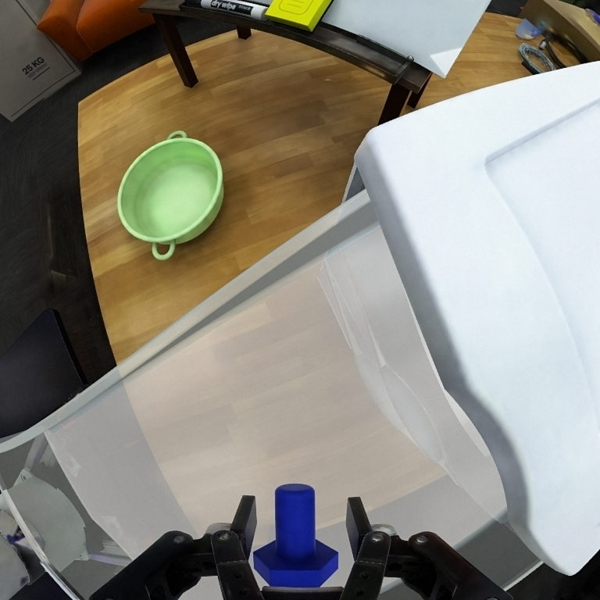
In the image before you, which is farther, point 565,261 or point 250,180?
point 250,180

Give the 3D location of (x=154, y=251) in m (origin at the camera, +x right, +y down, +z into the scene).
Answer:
(-0.186, -0.062, 0.356)

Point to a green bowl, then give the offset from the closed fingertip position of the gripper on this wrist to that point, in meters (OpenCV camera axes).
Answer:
(169,169), offset (-0.202, -0.321, 0.266)

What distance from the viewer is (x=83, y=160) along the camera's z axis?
42.2 centimetres

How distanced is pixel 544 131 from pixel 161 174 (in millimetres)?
472

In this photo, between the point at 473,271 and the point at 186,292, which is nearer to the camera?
the point at 473,271

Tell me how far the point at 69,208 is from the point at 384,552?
168.5 centimetres

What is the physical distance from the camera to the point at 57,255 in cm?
113.9

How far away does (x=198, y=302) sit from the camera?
396 mm

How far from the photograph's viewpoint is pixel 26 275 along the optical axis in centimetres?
113.1

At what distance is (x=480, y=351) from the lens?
86 mm

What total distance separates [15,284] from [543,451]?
1.932m

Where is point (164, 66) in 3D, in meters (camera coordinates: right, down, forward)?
(-0.272, -0.469, 0.442)

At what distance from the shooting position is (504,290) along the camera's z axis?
0.088 metres

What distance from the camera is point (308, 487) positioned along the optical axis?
0.147 metres

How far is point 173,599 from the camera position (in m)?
0.074

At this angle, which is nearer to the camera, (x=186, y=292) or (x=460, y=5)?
(x=460, y=5)

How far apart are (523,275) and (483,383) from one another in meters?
0.041
